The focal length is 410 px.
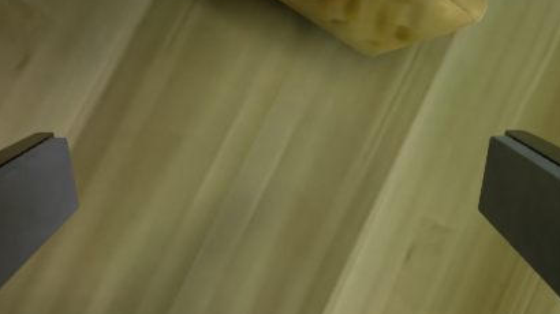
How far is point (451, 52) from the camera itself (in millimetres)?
218

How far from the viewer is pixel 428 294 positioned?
225 mm

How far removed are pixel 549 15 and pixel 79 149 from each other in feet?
0.845

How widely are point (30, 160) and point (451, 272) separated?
217 millimetres

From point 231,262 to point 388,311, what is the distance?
8.9 cm

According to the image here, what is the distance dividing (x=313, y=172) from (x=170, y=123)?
0.235ft

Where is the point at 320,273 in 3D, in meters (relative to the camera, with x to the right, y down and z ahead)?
(0.019, 0.057, 0.205)

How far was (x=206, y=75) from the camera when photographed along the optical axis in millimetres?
179

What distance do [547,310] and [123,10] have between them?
0.283 meters

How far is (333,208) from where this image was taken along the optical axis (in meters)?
0.204

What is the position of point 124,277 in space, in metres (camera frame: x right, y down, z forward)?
(-0.067, 0.052, 0.176)

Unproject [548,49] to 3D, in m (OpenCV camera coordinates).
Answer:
(0.152, -0.061, 0.238)

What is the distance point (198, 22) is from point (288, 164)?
77 mm

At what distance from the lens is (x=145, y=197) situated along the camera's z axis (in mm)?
175

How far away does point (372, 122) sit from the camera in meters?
0.207

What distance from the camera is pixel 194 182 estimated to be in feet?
0.596

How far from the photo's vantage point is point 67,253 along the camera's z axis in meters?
0.167

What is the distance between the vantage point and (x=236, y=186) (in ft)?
0.616
